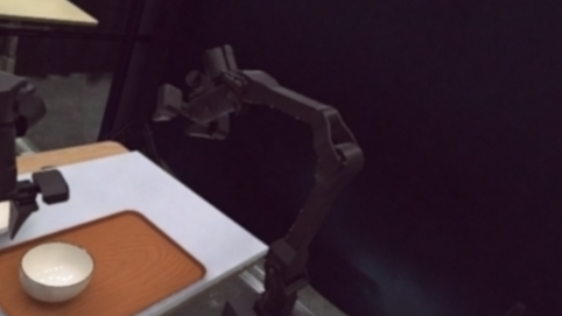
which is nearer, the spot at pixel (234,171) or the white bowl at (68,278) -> The white bowl at (68,278)
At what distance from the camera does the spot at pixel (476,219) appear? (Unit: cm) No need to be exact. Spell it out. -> One hundred seventy-eight centimetres
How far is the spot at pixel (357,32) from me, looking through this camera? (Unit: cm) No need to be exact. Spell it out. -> One hundred ninety-two centimetres
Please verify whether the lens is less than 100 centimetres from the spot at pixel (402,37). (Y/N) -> N
